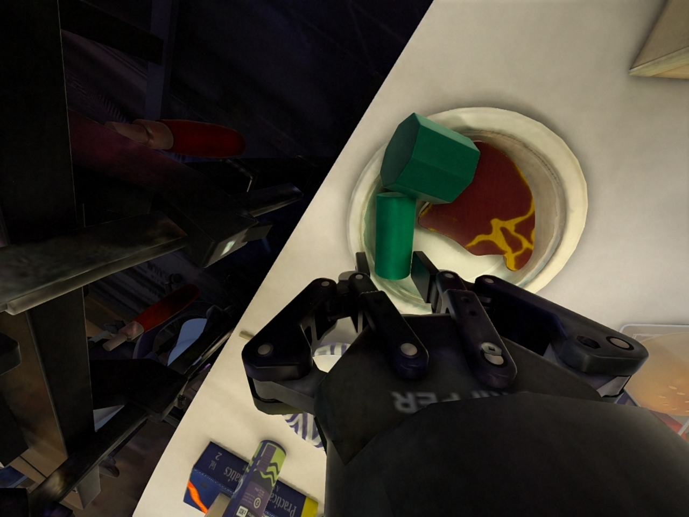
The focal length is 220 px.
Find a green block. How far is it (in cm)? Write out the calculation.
Location: (400, 222)
Endpoints: (375, 234), (413, 237)
Apparent size = sqrt((413 - 375)^2 + (237 - 234)^2) = 38 px
Real size: about 2.7 cm
Depth = focal length * real size / apparent size = 220 * 2.7 / 38 = 15.6 cm
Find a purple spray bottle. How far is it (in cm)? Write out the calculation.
Location: (272, 455)
Endpoints: (242, 476), (272, 491)
Apparent size = sqrt((272 - 242)^2 + (491 - 476)^2) = 34 px
Real size: about 5.1 cm
Depth = focal length * real size / apparent size = 220 * 5.1 / 34 = 33.0 cm
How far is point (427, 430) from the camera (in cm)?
3.6
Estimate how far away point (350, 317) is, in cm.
12.6
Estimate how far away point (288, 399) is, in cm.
7.5
